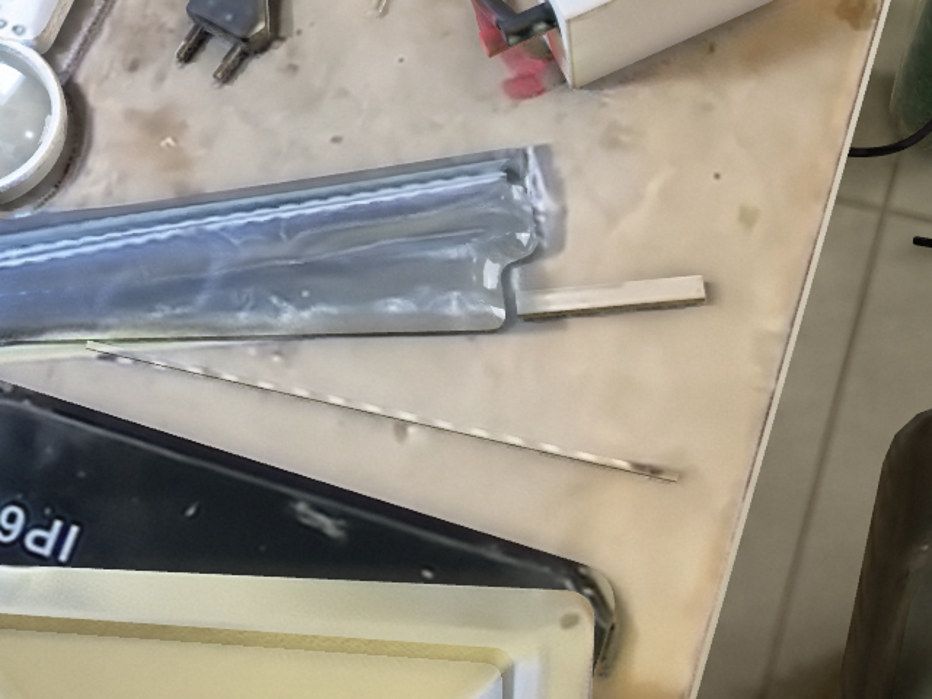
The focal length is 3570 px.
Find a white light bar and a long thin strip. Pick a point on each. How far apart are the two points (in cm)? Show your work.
White light bar: pixel (574, 299), depth ≈ 141.1 cm
Long thin strip: pixel (335, 401), depth ≈ 140.0 cm
Offset across the image ≈ 10.2 cm
Depth offset = 141.1 - 140.0 = 1.1 cm
Straight-line distance = √(offset across the image² + depth offset²) = √(10.2² + 1.1²) = 10.3 cm
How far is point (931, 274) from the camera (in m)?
2.175
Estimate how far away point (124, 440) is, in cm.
139.3
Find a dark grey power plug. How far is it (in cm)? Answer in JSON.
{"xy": [230, 22], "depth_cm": 145.2}
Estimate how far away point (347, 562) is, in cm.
137.1
